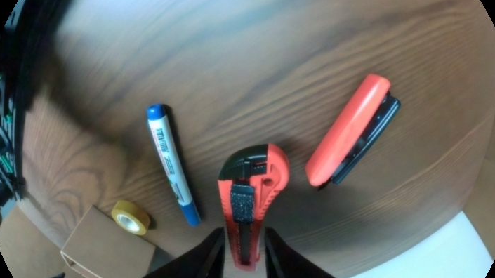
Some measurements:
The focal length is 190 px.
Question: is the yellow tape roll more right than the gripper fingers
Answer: nope

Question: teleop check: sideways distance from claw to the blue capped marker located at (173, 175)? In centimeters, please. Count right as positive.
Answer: -6.3

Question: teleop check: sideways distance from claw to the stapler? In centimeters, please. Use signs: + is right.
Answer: 8.8

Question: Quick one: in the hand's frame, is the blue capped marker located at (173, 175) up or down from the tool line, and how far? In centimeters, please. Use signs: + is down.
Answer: -2.9

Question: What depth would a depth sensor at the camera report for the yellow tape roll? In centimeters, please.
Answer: 21.3

